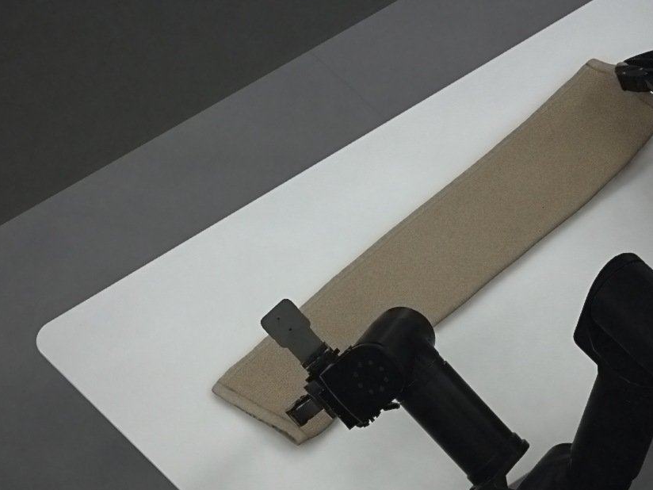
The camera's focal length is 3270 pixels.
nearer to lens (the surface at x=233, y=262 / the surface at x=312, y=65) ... the surface at x=233, y=262
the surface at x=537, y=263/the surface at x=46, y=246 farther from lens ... the surface at x=46, y=246
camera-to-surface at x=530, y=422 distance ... 4.23 metres
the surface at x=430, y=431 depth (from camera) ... 3.86 metres
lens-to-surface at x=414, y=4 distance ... 5.96 metres
